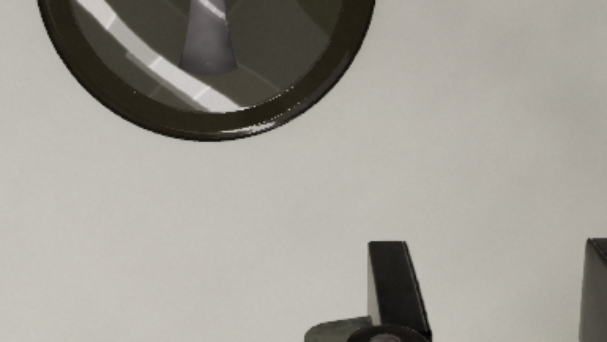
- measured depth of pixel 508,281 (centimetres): 34.3
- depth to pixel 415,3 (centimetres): 31.2
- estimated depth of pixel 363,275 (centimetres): 33.7
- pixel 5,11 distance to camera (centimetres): 30.1
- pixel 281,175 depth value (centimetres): 32.4
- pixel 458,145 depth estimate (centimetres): 32.7
